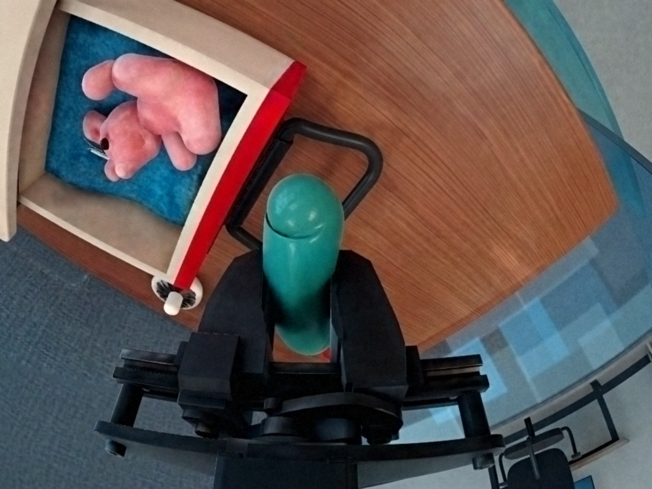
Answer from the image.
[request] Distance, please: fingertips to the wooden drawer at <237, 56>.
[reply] It measures 0.086 m.
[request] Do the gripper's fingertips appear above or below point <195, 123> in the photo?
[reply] In the photo, the gripper's fingertips are below point <195, 123>.
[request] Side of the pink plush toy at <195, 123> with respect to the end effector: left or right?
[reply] Confirmed: left.
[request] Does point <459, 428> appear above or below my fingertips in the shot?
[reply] Point <459, 428> appears below the fingertips in the shot.
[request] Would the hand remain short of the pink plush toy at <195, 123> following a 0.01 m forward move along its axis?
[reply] yes
